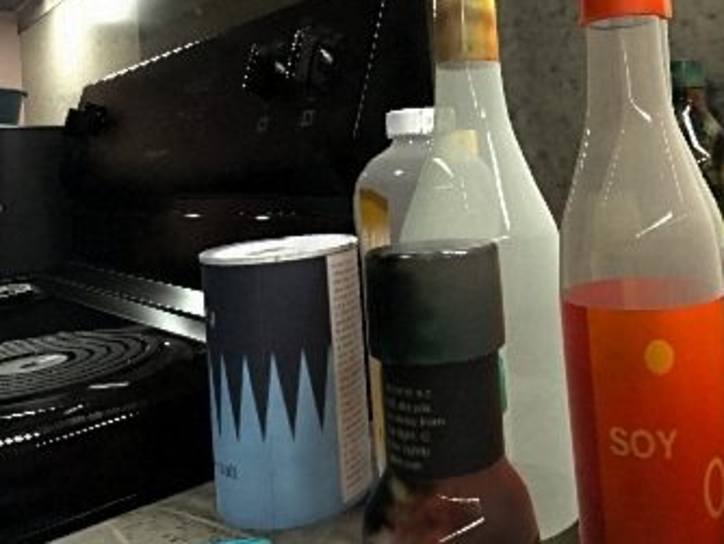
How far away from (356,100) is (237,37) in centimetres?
25.2

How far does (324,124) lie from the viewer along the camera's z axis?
21.00 inches

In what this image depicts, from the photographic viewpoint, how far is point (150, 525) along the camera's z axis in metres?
0.415

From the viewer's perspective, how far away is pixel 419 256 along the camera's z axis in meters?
0.161

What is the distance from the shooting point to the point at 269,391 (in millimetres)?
379

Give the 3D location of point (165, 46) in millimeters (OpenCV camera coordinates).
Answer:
(-297, -357, 1100)

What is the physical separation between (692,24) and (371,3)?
235 mm

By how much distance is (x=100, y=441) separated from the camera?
1.387ft

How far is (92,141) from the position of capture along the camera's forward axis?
1011 mm

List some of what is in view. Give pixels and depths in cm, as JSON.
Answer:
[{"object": "blue salt can", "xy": [265, 363], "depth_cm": 37.7}, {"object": "dark sauce bottle", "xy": [458, 493], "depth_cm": 16.9}]

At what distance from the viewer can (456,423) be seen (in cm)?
16.7

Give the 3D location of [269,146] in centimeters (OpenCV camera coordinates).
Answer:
(-7.4, -11.0, 59.7)

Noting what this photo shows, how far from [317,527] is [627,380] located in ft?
0.703

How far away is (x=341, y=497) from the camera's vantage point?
39.7 cm
